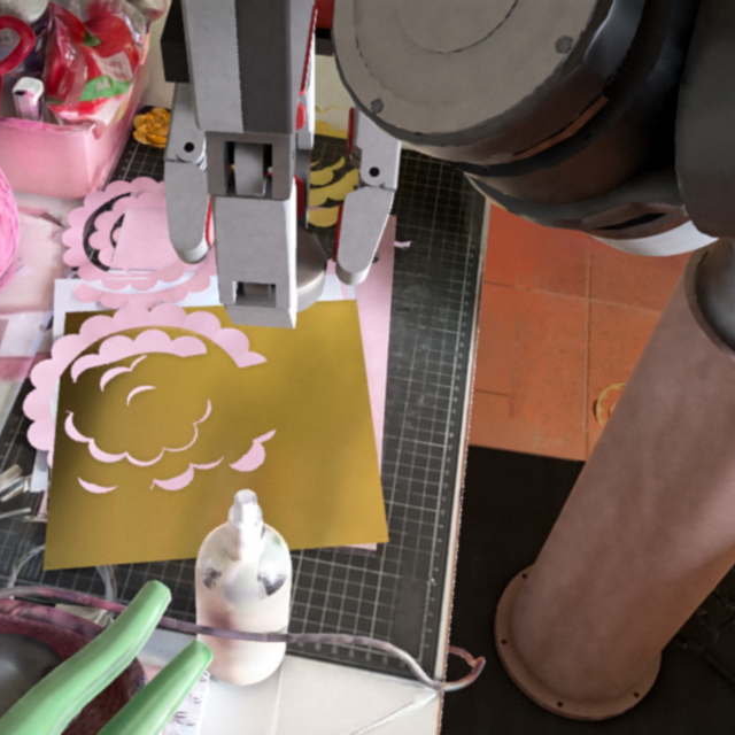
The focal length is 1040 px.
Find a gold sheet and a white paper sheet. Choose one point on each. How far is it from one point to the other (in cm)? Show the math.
Gold sheet: pixel (320, 427), depth ≈ 71.2 cm
White paper sheet: pixel (63, 287), depth ≈ 77.1 cm
Gap in the image plane ≈ 21.6 cm
Depth gap = 77.1 - 71.2 = 5.9 cm
Distance = √(gap in the image plane² + depth gap²) = √(21.6² + 5.9²) = 22.4 cm
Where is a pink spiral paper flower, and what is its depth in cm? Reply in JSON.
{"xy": [165, 312], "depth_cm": 75.9}
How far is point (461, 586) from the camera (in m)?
1.23
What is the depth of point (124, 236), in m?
0.81
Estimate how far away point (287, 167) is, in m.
0.46
